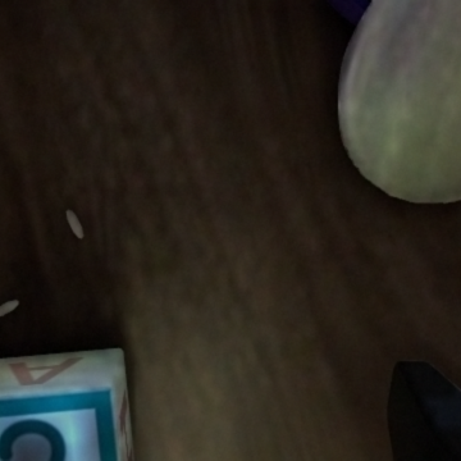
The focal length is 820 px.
(1) Distance and direction, both horizontal and vertical, from the gripper's aim to the wooden spoon? Answer in m. Count left and up as positive.
Solution: [-0.046, +0.022]
(2) Fingertips: closer than 0.04 metres to the point at 112,351?
Solution: no
(3) I'm trying to aim at the point at 63,112 — tell me the sideways and up/down shift. Answer in m. Count left and up as positive.
Solution: [+0.025, +0.012]
(4) How far ahead of the fingertips, in the direction they point, is the wooden spoon? Answer in m.
Solution: 0.056
(5) how far ahead of the gripper tips is the point at 63,112 along its axis
Answer in m.
Solution: 0.069
